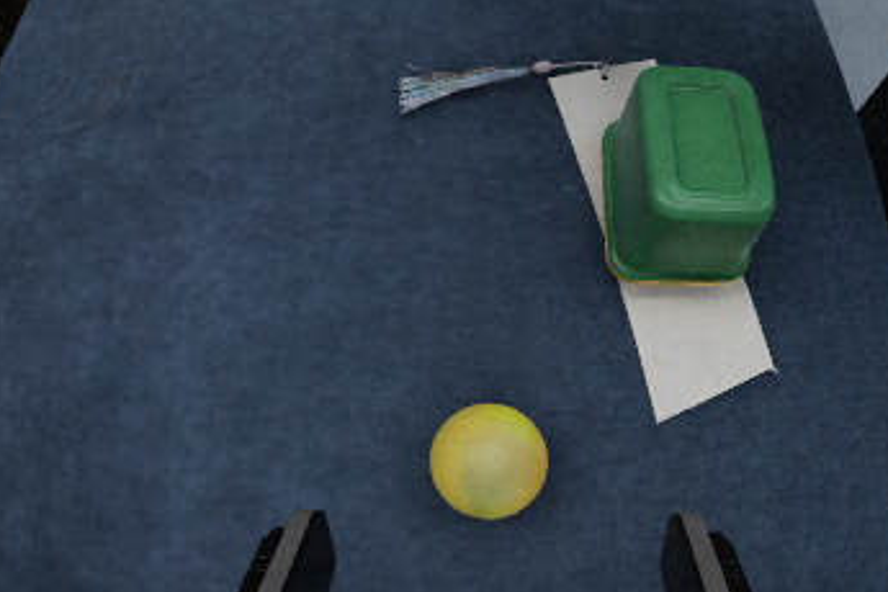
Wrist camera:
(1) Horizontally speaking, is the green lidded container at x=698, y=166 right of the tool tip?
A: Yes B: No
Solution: A
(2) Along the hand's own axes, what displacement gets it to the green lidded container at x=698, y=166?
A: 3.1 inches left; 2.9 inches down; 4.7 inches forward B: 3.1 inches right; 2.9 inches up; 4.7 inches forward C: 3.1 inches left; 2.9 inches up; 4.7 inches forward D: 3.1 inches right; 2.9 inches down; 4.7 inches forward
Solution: B
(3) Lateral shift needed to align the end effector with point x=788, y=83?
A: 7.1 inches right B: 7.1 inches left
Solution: A
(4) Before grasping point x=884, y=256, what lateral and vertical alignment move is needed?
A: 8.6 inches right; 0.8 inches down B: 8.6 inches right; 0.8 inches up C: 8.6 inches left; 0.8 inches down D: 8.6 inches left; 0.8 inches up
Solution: B
